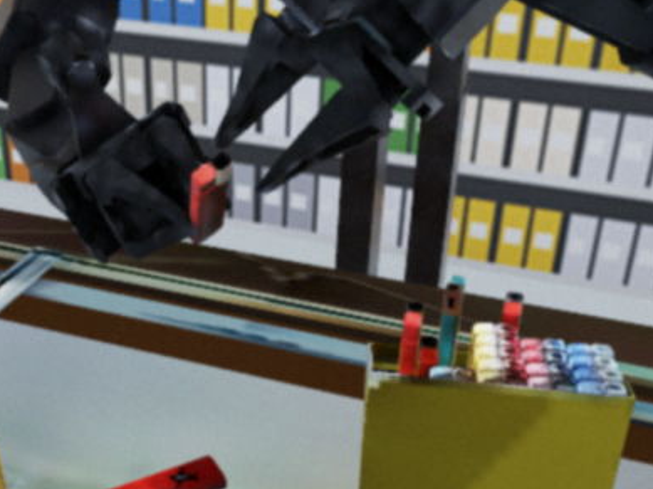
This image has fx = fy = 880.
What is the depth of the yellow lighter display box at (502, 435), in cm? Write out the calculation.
Physical size ~ 13.0 cm
Edge pixels: (362, 419), (622, 449)
Size in the image = sqrt((622 - 362)**2 + (449 - 419)**2) = 262 px
Depth = focal length * physical size / size in the image = 880 * 13.0 / 262 = 43.7 cm
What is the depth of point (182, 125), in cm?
59.0
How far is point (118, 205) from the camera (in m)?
0.549
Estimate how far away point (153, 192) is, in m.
0.516
